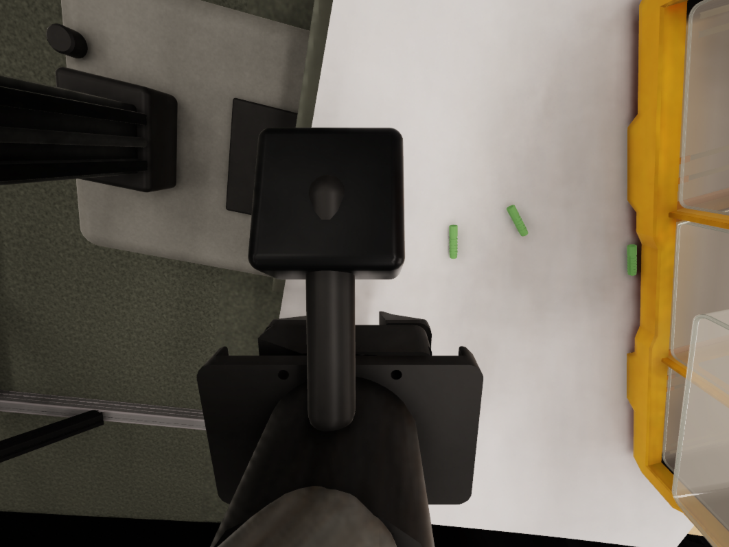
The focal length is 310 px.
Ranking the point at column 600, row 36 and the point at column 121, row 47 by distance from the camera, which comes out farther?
The point at column 121, row 47.
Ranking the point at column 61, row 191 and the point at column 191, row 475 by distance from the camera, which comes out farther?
The point at column 191, row 475.
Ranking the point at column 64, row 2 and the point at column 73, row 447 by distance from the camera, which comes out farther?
The point at column 73, row 447.
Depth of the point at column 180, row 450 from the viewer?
~1099 mm.
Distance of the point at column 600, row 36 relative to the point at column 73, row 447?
~1584 mm.
